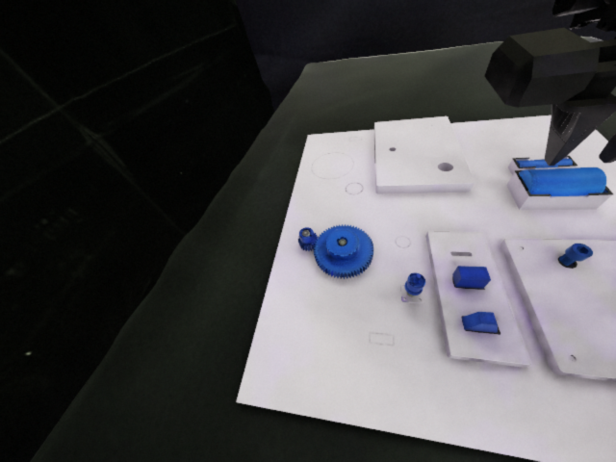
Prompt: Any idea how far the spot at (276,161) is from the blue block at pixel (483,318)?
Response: around 34.1 cm

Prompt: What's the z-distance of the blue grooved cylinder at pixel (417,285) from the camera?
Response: around 19.3 cm

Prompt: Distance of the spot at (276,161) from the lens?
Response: around 39.8 cm

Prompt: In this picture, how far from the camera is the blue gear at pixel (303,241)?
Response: around 25.4 cm

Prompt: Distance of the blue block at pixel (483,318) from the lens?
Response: around 17.0 cm

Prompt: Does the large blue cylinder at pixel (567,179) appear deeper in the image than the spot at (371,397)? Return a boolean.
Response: true

